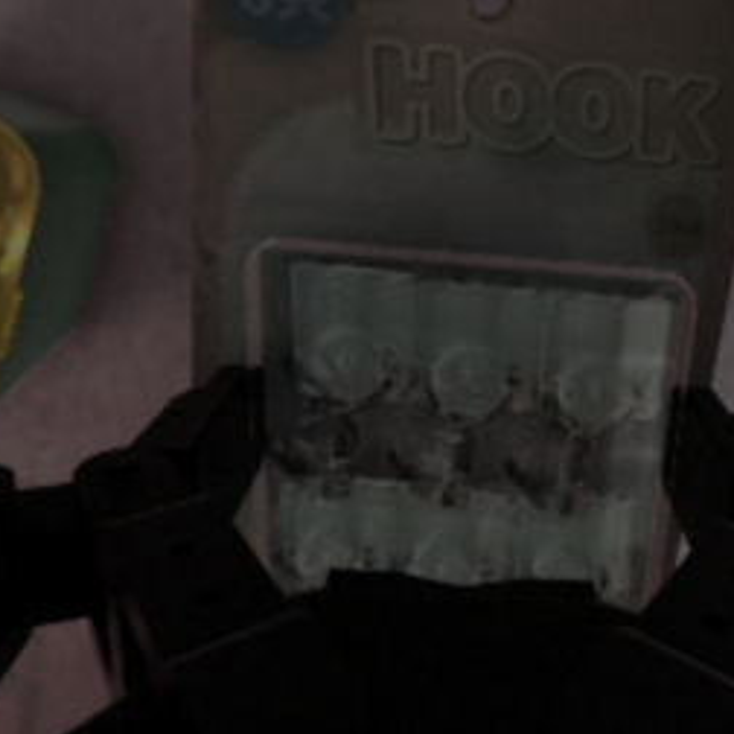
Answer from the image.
If I'm looking through this camera, how far away is pixel 374,59?
[a] 126 millimetres [b] 46 millimetres [c] 64 millimetres [d] 90 millimetres
[a]
Pixel 575,633 — depth?
[a] 266 millimetres [b] 43 millimetres [c] 144 millimetres [d] 78 millimetres
[d]
What's the depth of pixel 659,653 in this frame?
[a] 15 millimetres [b] 40 millimetres [c] 64 millimetres [d] 25 millimetres
[c]
does the camera sit more than 32 millimetres from pixel 569,627
[a] Yes [b] No
[a]
When you look at this picture and think about how far things are from the camera, which would you say is nearer, pixel 324,97 or pixel 164,616?
[a] pixel 164,616 [b] pixel 324,97
[a]
How far is pixel 569,627 from pixel 575,633?
1 millimetre
Find the depth of pixel 482,152.
[a] 130 millimetres [b] 205 millimetres
[a]
How much is the distance from pixel 659,653 to pixel 164,616?
[a] 90 millimetres [b] 182 millimetres [c] 22 millimetres [d] 45 millimetres
[d]
